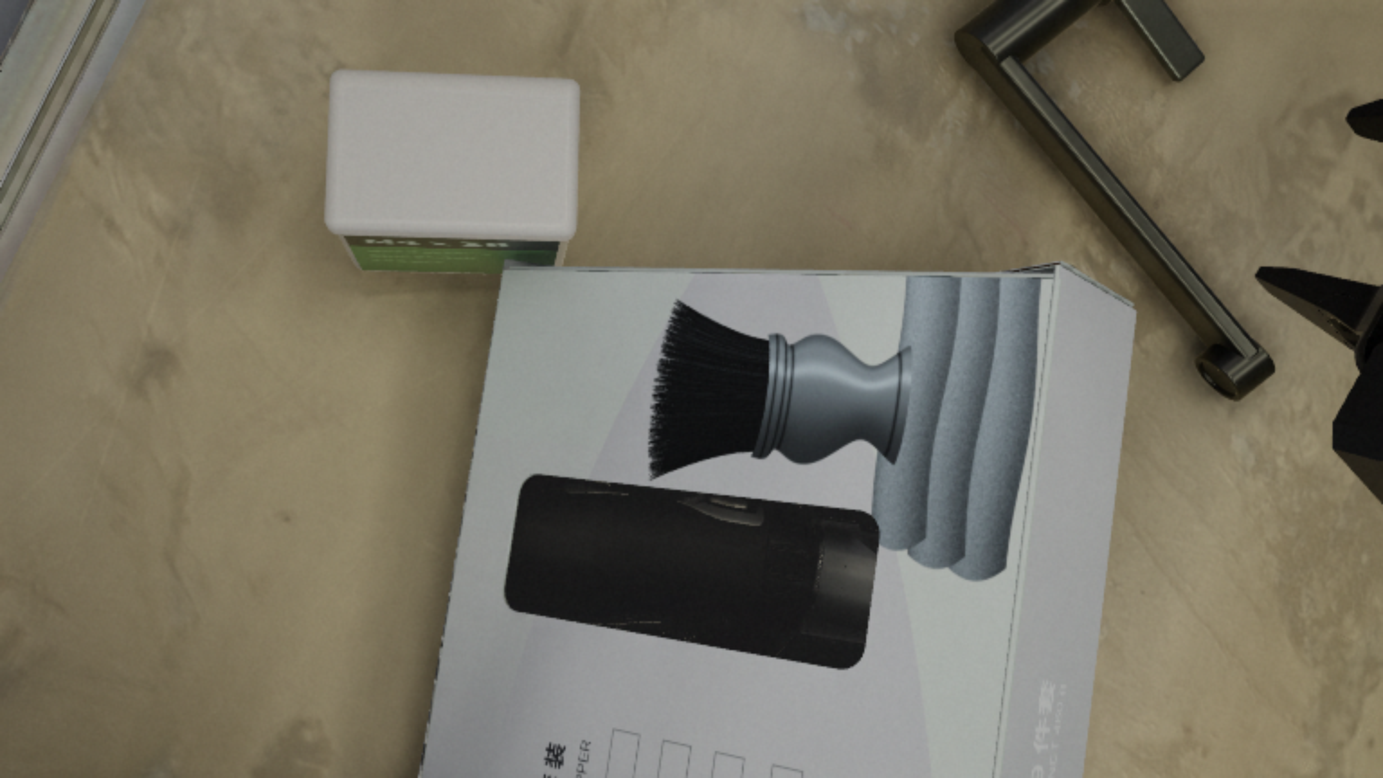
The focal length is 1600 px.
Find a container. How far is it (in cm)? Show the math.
Pixel: (409, 179)
Endpoints: (327, 151), (577, 161)
Size in the image = √((577 − 327)² + (161 − 151)²) = 250 px
Real size ≈ 8.4 cm
Depth = focal length × real size / size in the image = 1600 × 8.4 / 250 = 53.8 cm
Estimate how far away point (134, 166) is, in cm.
63.1
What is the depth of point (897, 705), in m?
0.467
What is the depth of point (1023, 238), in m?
0.677
